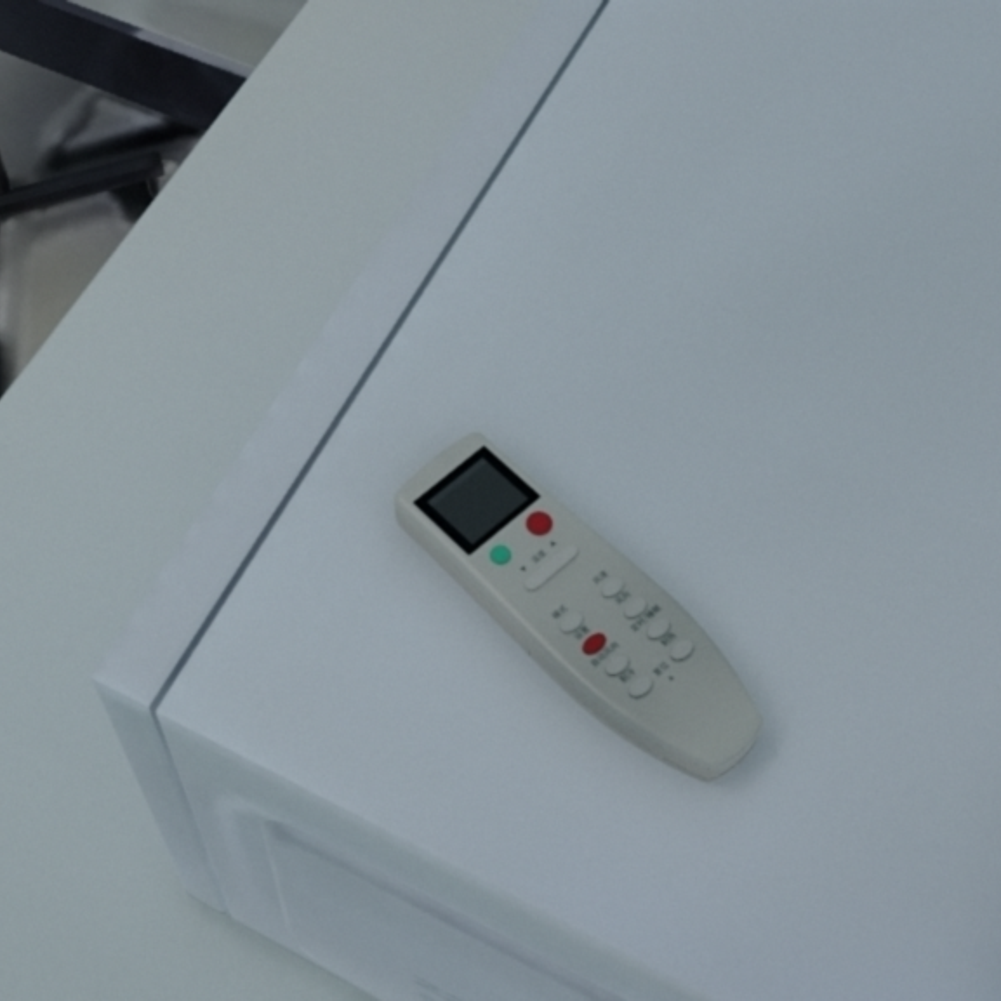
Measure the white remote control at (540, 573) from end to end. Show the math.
True span ≈ 13.0 cm
Endpoints: (420, 468), (745, 752)
Span in the image = √((745 − 420)² + (752 − 468)²) = 432 px
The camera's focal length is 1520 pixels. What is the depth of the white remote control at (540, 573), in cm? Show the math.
Distance = focal length × true span / span in the image = 1520 × 13.0 / 432 = 45.7 cm
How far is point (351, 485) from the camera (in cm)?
50.4
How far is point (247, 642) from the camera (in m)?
0.479
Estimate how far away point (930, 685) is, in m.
0.452
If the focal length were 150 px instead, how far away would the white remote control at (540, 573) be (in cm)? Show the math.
Distance = focal length × true span / span in the image = 150 × 13.0 / 432 = 4.5 cm
